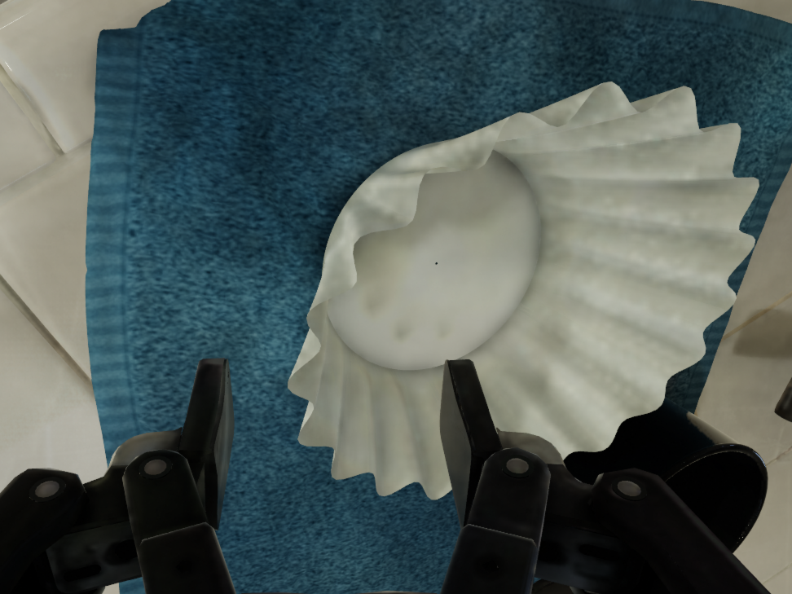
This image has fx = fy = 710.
In the left-right direction, how far is the white coffee filter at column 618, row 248 from the fingers?
[A] left 9.8 cm
[B] right 9.8 cm
B
fingertips to the spot at column 734, row 454 under 30 cm?
[A] No
[B] Yes
B
Compute the distance from the fingertips to the spot at column 766, row 160.
[A] 35.4 cm
[B] 10.5 cm
[C] 23.6 cm
[D] 15.8 cm
C
In the approach direction, what's the distance between the fingertips and the white coffee filter?
[A] 7.8 cm
[B] 4.1 cm
[C] 2.2 cm
[D] 14.7 cm
A
What distance along the pointing axis separates the jaws from the spot at column 353, row 380?
[A] 6.5 cm
[B] 22.2 cm
[C] 12.0 cm
A
